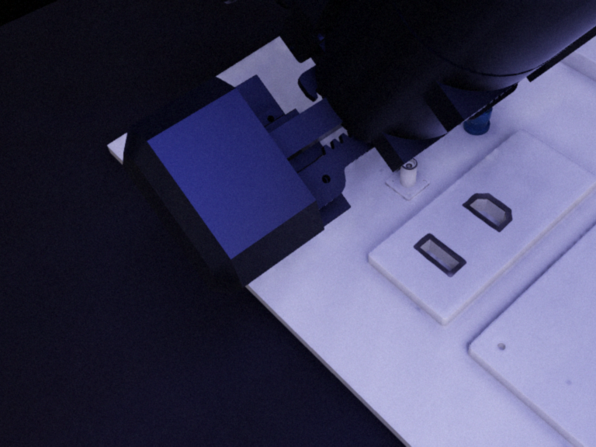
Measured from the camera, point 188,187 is 214 mm away.
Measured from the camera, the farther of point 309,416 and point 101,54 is point 101,54.
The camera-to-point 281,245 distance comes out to 223 mm.
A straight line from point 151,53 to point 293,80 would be 101 mm long.
